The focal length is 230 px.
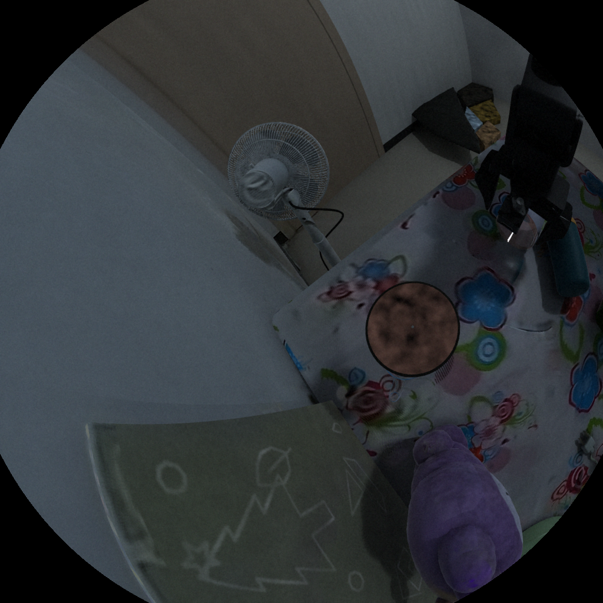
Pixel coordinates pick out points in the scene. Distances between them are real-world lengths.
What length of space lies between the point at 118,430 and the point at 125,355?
0.192 ft

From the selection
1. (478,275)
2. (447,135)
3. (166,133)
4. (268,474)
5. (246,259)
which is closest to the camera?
(268,474)

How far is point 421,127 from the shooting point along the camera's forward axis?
1291mm

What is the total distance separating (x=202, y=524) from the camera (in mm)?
70

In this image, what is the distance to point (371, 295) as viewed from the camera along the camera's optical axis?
1.090 feet

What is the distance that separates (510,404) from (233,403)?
0.329 m

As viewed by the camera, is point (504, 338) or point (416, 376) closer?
point (416, 376)

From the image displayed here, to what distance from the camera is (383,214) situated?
1212 millimetres

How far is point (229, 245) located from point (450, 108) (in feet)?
6.051

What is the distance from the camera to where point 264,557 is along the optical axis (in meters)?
0.071

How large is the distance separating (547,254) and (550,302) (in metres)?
0.080

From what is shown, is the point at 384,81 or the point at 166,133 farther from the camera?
the point at 384,81

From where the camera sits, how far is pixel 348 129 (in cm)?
109.7

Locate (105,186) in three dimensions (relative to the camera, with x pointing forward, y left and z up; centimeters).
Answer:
(19.3, 24.6, 14.4)

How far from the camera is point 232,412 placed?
0.577ft

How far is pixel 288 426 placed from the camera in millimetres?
192

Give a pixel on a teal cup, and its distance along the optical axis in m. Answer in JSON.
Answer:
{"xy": [561, 275], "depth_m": 0.166}

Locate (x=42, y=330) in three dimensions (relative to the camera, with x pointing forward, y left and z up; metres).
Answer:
(0.071, 0.145, -0.016)

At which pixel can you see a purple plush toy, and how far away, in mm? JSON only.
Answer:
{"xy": [439, 523], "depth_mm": 72}
